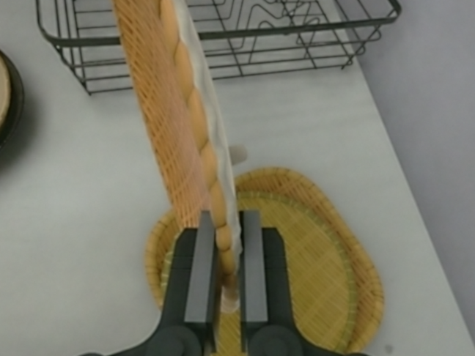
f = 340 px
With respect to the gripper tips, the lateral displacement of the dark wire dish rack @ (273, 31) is 3.5cm to the right.
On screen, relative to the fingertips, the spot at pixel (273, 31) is higher.
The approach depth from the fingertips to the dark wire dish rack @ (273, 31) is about 30.6cm.
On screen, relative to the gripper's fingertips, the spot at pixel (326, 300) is lower.
